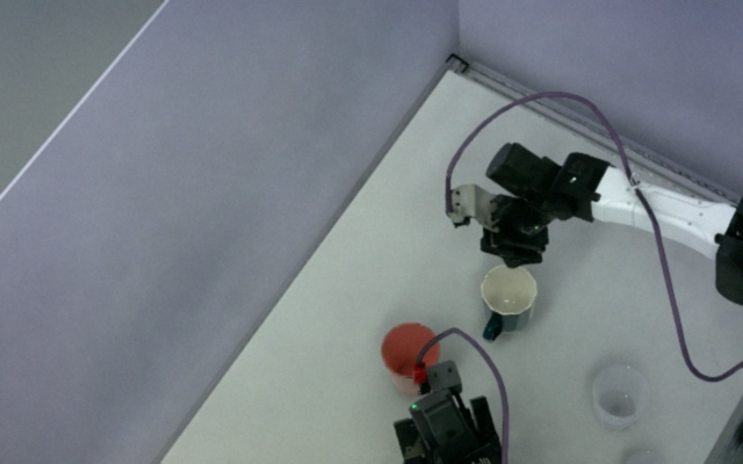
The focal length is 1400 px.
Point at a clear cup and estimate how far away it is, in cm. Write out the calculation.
Position in the image: (617, 411)
Endpoints: (621, 364), (621, 430)
Apparent size = 430 − 364 = 66 px
Physical size ≈ 10.5 cm
Distance from the camera = focal length × physical size ÷ apparent size = 1400 × 10.5 ÷ 66 = 222.7 cm
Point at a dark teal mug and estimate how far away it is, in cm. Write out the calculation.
Position in the image: (503, 305)
Endpoints: (483, 304), (535, 302)
Apparent size = √((535 − 483)² + (304 − 302)²) = 52 px
Physical size ≈ 7.9 cm
Distance from the camera = focal length × physical size ÷ apparent size = 1400 × 7.9 ÷ 52 = 212.7 cm
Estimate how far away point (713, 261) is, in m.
2.244
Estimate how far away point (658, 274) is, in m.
2.241
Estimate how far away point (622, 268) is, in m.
2.249
